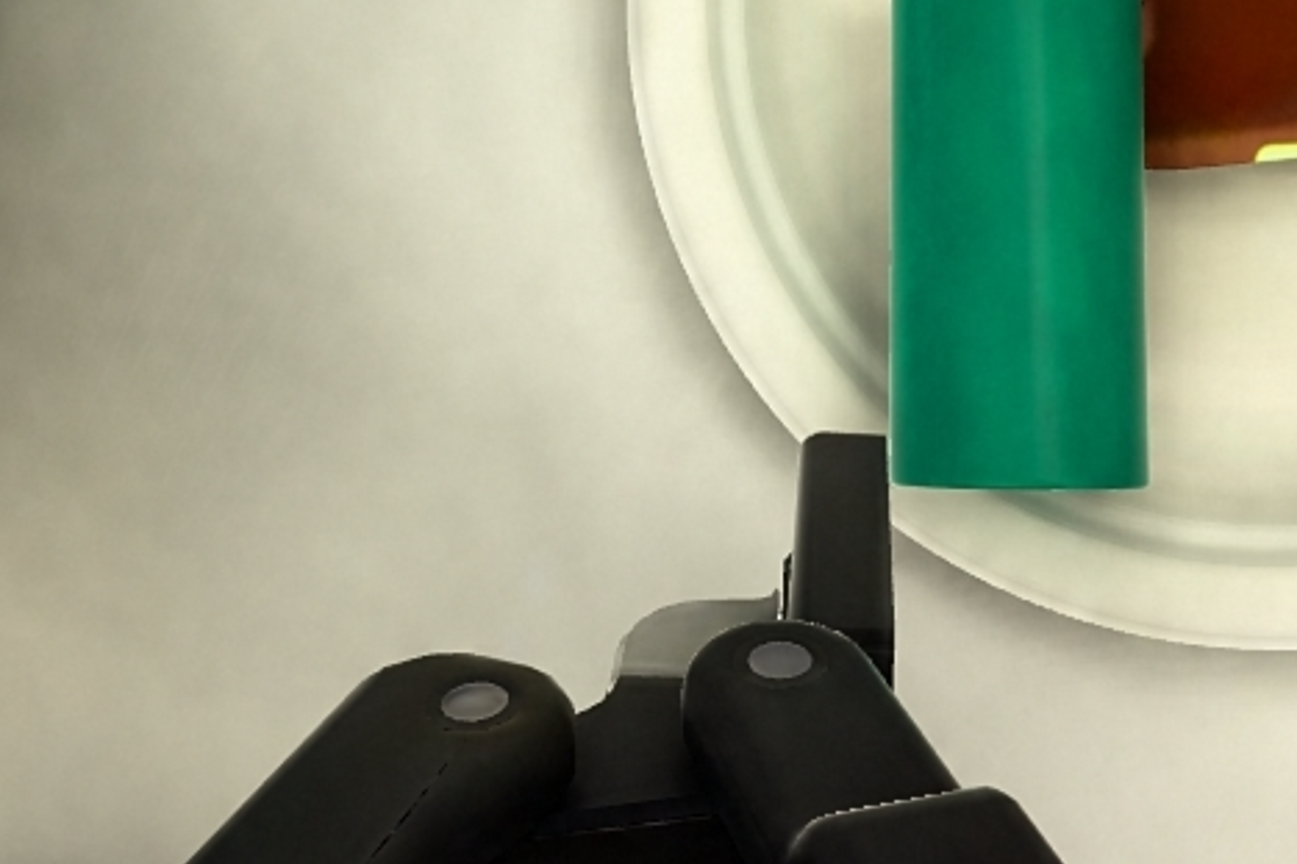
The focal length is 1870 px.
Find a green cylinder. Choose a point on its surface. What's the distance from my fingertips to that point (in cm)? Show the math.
Where the fingertips would meet: pixel (1156, 525), depth ≈ 16.7 cm
Green cylinder: pixel (970, 315), depth ≈ 20.1 cm
Forward = object depth - fingertip depth = 20.1 - 16.7 = 3.4 cm
Right of the fingertips ≈ -1.4 cm
Down from the fingertips ≈ -1.6 cm
Distance = sqrt(forward^2 + right^2 + down^2) = sqrt(3.4^2 + (-1.4)^2 + (-1.6)^2) = 4.0 cm
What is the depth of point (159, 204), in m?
0.255
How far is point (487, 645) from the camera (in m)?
0.250
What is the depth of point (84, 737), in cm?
25.9
